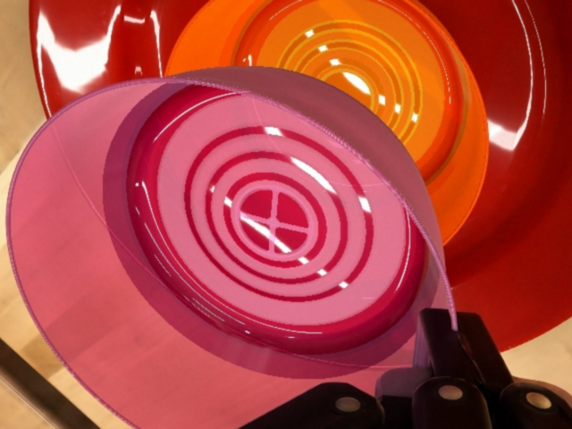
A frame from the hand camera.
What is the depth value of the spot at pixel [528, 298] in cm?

28

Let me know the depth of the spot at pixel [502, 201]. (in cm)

28

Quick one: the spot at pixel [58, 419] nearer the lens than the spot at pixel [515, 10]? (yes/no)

No

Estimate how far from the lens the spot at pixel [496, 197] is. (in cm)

28

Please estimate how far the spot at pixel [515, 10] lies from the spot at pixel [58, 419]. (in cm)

40

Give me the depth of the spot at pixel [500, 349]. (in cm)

29

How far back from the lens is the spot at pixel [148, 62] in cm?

30

